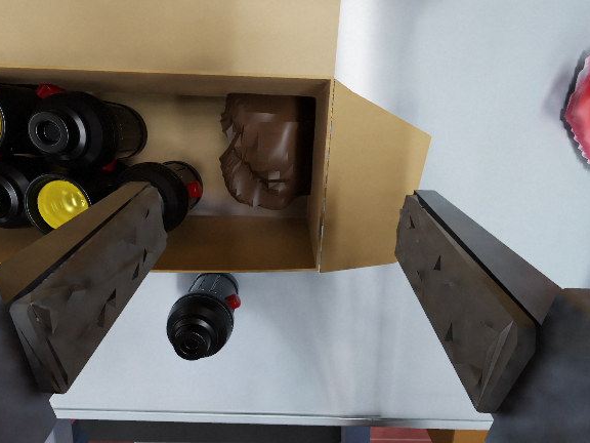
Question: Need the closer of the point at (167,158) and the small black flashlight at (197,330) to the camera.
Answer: small black flashlight at (197,330)

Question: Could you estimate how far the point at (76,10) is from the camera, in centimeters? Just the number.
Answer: 11.0

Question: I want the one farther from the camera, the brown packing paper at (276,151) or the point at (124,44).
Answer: brown packing paper at (276,151)

